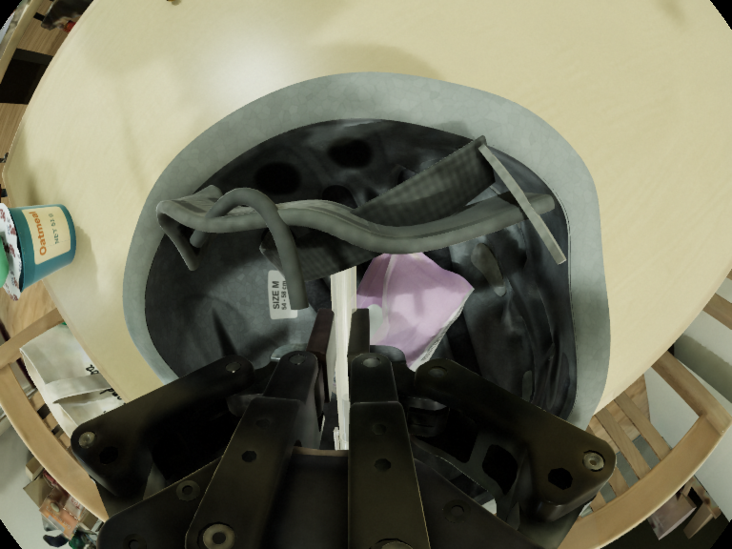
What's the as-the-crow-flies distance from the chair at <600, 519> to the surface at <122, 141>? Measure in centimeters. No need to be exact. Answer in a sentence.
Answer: I'd say 76 centimetres.
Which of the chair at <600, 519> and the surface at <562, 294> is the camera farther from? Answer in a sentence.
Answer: I think the chair at <600, 519>.
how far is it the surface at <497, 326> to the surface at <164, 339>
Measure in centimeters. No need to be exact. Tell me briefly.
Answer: Approximately 18 centimetres.
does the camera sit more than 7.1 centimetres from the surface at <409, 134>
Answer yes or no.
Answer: Yes
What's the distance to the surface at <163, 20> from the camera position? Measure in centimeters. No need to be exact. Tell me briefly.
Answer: 16 centimetres.
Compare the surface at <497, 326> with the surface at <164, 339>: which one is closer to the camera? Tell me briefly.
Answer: the surface at <164, 339>
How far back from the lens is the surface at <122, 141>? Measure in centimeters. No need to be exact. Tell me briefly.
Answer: Looks like 19 centimetres.
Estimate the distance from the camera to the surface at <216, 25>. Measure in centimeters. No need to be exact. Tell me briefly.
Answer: 16 centimetres.
